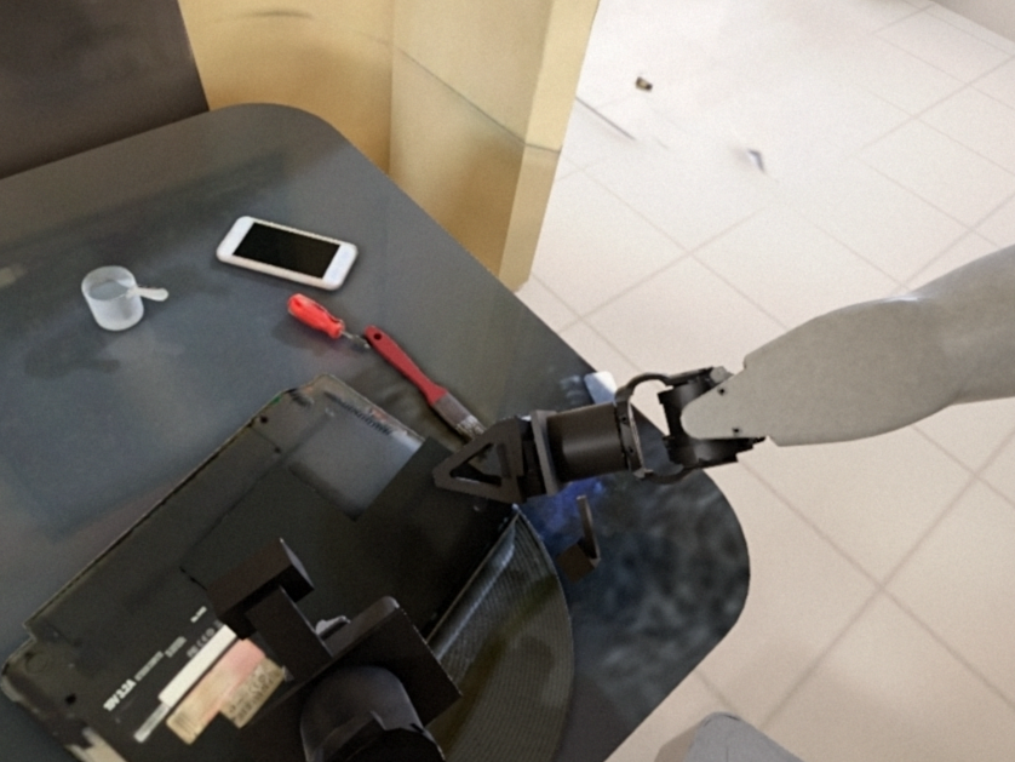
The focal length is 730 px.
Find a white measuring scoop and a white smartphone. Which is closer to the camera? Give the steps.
White measuring scoop: pixel (101, 291), depth: about 75.3 cm
White smartphone: pixel (273, 241), depth: about 83.8 cm
Comparison: 75.3 < 83.8
Closer: white measuring scoop
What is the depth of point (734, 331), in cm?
193.2
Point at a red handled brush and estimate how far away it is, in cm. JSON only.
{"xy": [441, 401], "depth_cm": 72.8}
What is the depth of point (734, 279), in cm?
205.8
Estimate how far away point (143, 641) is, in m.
0.530
